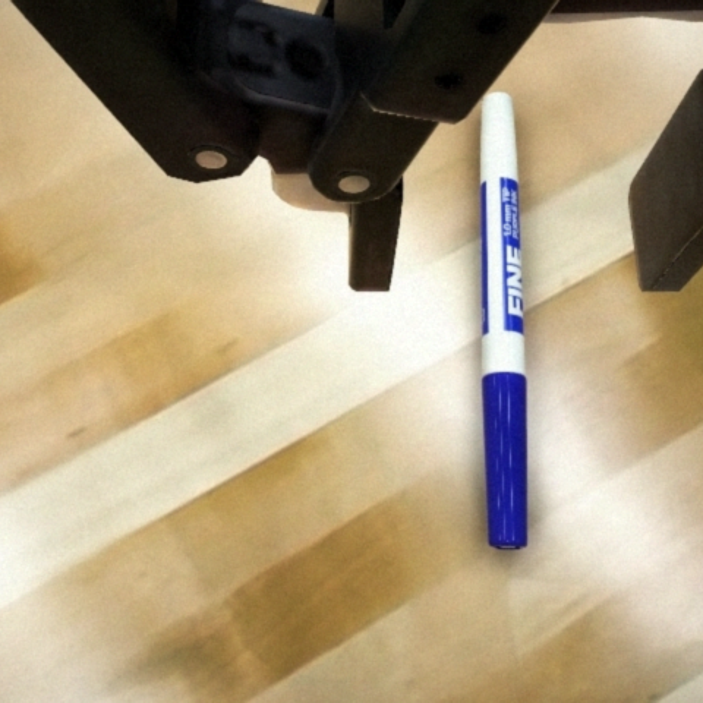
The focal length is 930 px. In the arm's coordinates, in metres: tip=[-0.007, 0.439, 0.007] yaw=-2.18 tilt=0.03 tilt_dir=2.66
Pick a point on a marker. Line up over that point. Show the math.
Marker: pixel (506, 322)
Going straight down, the gripper lands at: (443, 392)
Error right in the picture ≈ 0.017 m
Error up in the picture ≈ 0.016 m
Picture right, in the arm's axes = (cos(yaw), sin(yaw)) = (cos(-2.18), sin(-2.18)) = (-0.572, -0.820)
Picture up, in the arm's axes = (-sin(yaw), cos(yaw)) = (0.820, -0.572)
Move = error right × picture right + error up × picture up = 0.017 × (-0.572, -0.820) + 0.016 × (0.820, -0.572) = (0.003, -0.023) m
New position = tip + move = (-0.007, 0.439) + (0.003, -0.023) = (-0.004, 0.416) m
Distance to move = √(0.003² + (-0.023)²) = 0.023 m
Lined up before the move (within 0.02 m)? 0.023 ≥ 0.02, so no
